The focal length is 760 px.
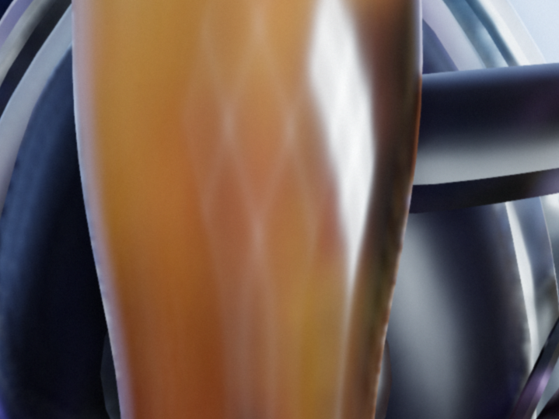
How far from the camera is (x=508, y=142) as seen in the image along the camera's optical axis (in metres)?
0.08

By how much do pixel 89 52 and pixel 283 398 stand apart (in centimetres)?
3.4

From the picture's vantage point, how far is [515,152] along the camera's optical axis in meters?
0.08

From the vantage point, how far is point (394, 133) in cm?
6.3

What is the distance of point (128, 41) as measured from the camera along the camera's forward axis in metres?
0.06

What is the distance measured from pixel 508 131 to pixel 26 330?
3.16 inches

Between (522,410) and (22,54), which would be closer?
(522,410)

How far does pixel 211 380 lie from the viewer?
6.4 centimetres

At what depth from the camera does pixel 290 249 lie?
0.06m

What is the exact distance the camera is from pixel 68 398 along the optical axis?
4.64 inches

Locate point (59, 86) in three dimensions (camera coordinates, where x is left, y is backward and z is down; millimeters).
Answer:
(38, -129, -21)

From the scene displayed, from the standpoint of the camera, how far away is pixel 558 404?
11.0cm

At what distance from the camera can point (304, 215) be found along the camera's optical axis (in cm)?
6.1

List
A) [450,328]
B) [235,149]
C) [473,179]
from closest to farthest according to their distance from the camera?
[235,149] → [473,179] → [450,328]

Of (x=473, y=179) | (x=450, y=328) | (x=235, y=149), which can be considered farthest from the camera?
(x=450, y=328)

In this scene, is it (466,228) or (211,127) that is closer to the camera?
(211,127)

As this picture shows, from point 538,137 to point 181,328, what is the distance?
44mm

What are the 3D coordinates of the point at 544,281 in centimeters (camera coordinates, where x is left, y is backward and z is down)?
(-5.1, -15.0, 1.4)

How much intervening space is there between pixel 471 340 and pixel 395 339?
13mm

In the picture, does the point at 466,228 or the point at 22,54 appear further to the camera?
the point at 22,54

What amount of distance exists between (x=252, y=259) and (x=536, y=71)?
0.152 ft

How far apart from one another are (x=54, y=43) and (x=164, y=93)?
0.09 metres

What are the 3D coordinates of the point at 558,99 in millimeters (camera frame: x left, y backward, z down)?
(-30, -85, -12)
